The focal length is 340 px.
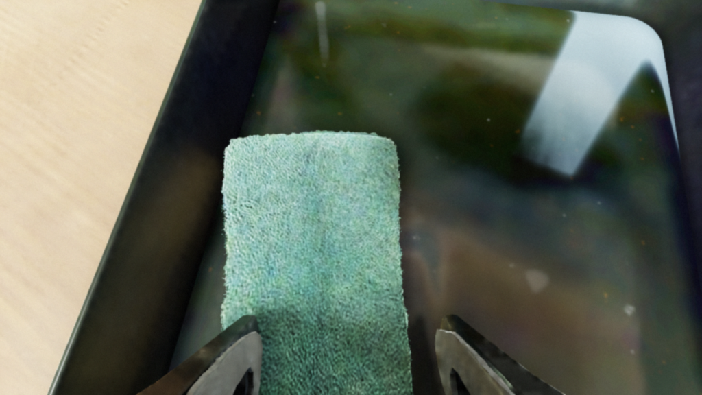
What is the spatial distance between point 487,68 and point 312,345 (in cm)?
12.8

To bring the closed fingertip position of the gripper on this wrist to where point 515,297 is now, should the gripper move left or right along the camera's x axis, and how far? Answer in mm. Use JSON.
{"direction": "right", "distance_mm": 56}

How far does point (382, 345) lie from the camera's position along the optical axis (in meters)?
0.094

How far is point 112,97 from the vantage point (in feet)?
0.498

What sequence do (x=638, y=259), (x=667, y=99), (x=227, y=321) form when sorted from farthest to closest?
(x=667, y=99)
(x=638, y=259)
(x=227, y=321)

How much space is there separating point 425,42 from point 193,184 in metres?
0.112

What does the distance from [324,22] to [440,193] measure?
0.094 m

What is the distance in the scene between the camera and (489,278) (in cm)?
11.7

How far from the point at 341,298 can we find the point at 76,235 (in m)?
0.110

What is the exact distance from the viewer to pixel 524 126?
136 mm

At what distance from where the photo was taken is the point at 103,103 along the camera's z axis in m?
0.151

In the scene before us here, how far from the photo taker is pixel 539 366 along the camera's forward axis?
0.108 meters

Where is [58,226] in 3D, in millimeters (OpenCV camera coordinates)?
(-114, 11, 133)

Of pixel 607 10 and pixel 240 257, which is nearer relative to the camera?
pixel 240 257

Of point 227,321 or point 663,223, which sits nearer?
point 227,321

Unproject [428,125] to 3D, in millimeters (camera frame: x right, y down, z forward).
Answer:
(31, -29, 137)

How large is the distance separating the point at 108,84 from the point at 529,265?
190 mm

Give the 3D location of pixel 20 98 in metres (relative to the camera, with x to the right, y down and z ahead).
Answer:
(-0.148, -0.044, 0.153)

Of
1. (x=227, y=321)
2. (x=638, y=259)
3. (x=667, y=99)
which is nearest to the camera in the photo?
(x=227, y=321)

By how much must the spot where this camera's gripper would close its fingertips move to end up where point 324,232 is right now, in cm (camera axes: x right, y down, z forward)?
(-0.7, -2.7, 0.8)

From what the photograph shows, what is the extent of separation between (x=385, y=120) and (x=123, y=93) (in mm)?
117

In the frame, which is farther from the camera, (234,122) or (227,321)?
(234,122)

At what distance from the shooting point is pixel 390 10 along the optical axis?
6.15 inches

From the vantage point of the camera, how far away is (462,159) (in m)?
0.132

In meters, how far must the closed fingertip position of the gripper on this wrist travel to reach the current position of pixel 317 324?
0.009

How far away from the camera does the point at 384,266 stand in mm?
100

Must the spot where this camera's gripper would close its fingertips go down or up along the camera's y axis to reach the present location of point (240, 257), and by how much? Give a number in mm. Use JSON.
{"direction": "up", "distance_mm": 20}
